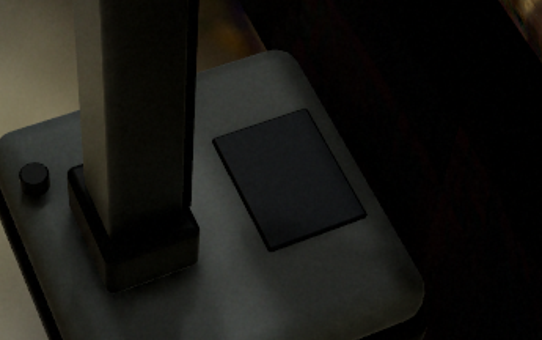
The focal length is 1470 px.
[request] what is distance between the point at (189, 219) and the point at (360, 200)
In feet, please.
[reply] 0.9 feet
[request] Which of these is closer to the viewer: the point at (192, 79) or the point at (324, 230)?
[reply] The point at (192, 79)
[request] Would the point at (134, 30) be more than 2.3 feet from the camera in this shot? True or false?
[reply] True
